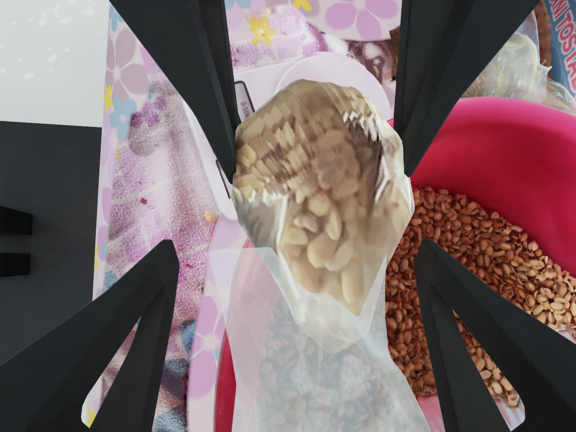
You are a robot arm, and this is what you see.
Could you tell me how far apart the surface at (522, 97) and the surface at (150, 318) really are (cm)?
42.2 cm

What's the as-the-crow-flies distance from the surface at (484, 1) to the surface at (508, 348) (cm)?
7.7 cm

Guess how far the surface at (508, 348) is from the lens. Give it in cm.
7.9 cm

